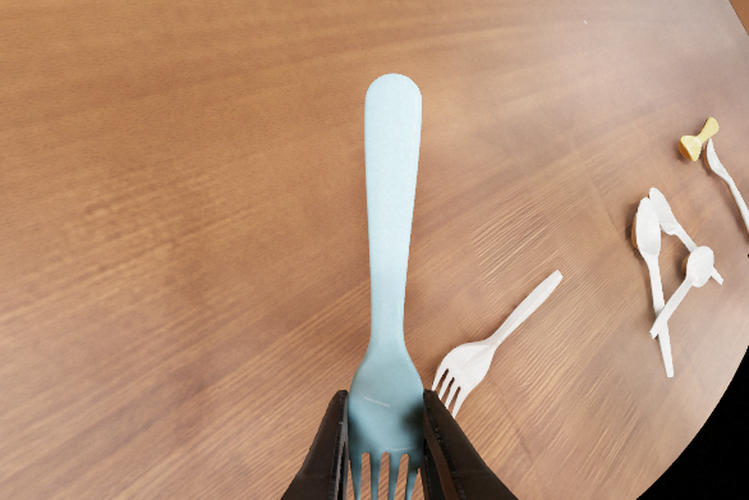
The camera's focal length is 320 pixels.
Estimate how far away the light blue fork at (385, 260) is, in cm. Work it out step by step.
Real size ≈ 13.1 cm
Edge pixels: (385, 74), (385, 451)
Size in the image = 451 - 74 = 377 px
Depth = focal length × real size / size in the image = 320 × 13.1 / 377 = 11.1 cm
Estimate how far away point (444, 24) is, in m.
0.27
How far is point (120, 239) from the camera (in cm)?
14.4
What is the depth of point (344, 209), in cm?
19.3
